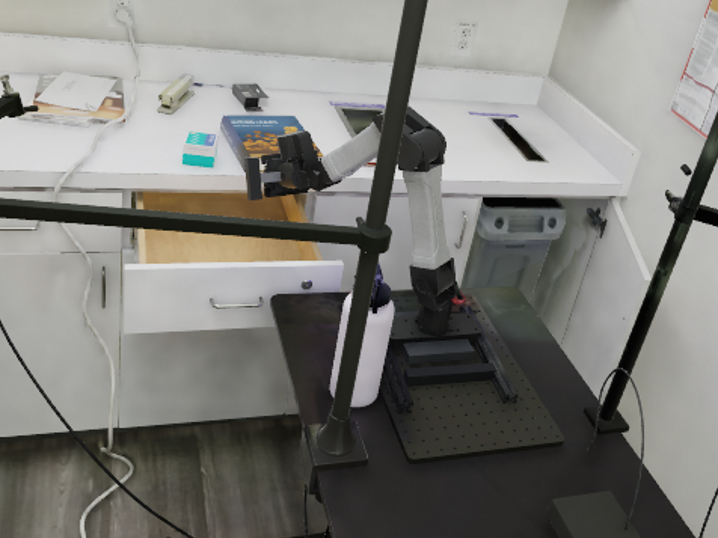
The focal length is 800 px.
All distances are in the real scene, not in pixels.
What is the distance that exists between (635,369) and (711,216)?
104.2cm

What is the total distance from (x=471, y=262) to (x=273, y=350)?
61.0cm

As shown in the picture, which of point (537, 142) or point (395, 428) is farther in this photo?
point (537, 142)

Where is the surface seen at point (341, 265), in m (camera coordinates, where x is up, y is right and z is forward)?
(0.008, -0.035, 1.739)

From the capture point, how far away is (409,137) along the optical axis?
1.45 meters

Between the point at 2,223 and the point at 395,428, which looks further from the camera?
the point at 2,223

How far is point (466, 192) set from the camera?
2088 millimetres

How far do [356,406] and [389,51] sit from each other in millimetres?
1356

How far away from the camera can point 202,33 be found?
7.528ft

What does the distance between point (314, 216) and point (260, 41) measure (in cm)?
65.6

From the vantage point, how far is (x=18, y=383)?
2.08 m

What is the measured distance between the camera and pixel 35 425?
216.4 cm

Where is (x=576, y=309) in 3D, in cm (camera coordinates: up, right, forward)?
(-12.5, 66.5, 241.6)

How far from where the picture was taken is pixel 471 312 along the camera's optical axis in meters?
1.72

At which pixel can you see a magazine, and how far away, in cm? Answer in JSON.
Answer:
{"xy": [112, 104], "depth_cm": 207.5}

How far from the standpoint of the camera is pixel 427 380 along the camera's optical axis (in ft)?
5.00

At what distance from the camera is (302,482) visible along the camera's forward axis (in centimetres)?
230.1
